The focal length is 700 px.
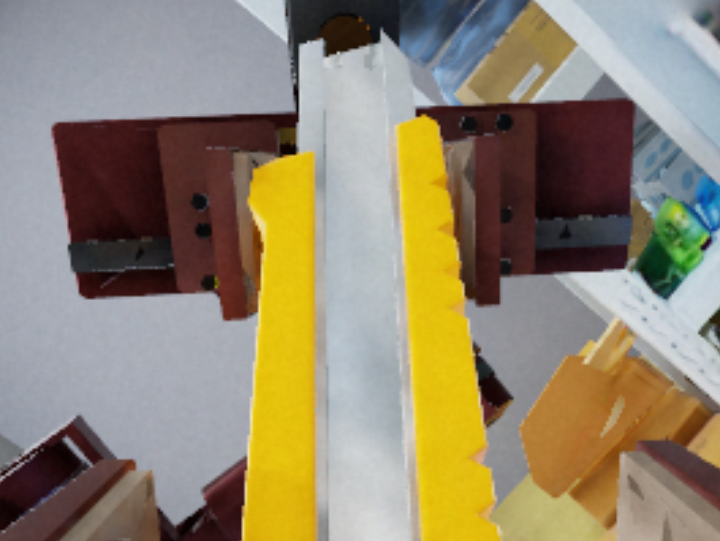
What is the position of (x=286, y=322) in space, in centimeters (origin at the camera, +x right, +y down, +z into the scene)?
(-0.9, 0.7, 8.9)

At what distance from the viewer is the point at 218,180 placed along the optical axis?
0.098m

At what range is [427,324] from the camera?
3.44 inches

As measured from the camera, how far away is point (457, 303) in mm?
89

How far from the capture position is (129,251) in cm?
17.6

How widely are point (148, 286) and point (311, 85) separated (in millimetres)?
90

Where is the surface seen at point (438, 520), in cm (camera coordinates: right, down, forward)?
(0.9, 2.8, 7.5)

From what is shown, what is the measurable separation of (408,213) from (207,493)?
537 mm

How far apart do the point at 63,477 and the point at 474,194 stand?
0.536m

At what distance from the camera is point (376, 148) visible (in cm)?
10.6

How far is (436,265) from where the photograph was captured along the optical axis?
9.2cm

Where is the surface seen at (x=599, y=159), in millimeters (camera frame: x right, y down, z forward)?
(60, -27, 179)

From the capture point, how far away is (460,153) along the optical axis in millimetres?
99

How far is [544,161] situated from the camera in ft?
0.586

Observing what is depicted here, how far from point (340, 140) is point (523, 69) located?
92.1cm

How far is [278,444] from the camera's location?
8.0 centimetres
